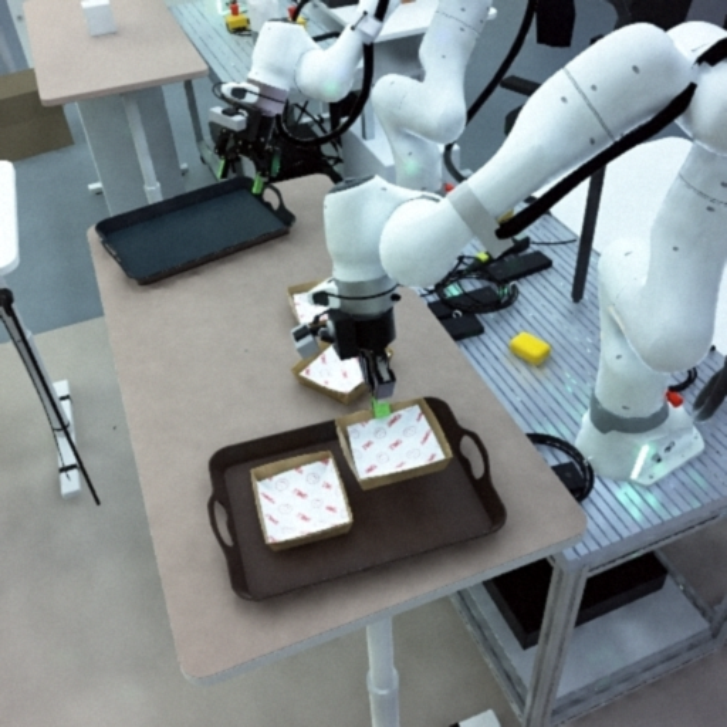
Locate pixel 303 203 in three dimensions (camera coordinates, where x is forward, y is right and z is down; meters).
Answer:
(1.829, -0.146, -0.386)

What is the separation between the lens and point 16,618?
204.1 cm

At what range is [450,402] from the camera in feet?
4.26

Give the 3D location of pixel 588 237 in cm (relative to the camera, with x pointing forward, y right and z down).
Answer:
(156.7, 46.6, -26.0)

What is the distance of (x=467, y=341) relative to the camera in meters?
1.61

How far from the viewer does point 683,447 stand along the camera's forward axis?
133.8 centimetres

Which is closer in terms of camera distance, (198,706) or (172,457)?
(172,457)

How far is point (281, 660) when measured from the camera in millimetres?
1913

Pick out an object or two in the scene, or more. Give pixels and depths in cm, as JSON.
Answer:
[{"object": "white printed paper", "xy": [293, 492], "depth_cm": 115.4}, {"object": "brown paper box", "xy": [344, 421], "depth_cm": 114.6}, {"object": "black tray", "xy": [139, 239], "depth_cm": 173.6}, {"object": "yellow block", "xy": [524, 341], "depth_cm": 155.1}]

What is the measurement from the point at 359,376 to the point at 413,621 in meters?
0.91

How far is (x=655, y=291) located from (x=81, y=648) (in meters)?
1.69

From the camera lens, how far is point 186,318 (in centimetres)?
151.1

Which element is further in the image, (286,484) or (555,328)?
(555,328)

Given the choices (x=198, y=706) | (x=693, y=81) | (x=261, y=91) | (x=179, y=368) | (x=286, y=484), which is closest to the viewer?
(x=693, y=81)

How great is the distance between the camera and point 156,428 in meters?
1.29

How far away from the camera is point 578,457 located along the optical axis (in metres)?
1.33

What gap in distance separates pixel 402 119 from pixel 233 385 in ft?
2.46

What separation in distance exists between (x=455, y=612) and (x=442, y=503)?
972 mm
